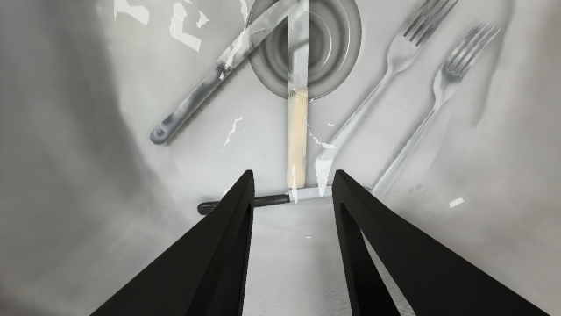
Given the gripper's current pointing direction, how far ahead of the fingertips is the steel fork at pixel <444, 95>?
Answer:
~4.0 in.
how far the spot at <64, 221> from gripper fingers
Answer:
~7.1 in.
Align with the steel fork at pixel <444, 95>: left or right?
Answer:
Right.
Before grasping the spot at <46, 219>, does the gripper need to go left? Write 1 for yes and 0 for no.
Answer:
1
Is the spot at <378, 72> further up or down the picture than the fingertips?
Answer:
Up.
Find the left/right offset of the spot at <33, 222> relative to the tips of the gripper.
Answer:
Left 6.8 in.
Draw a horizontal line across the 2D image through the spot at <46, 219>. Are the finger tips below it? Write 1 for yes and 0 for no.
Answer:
0.
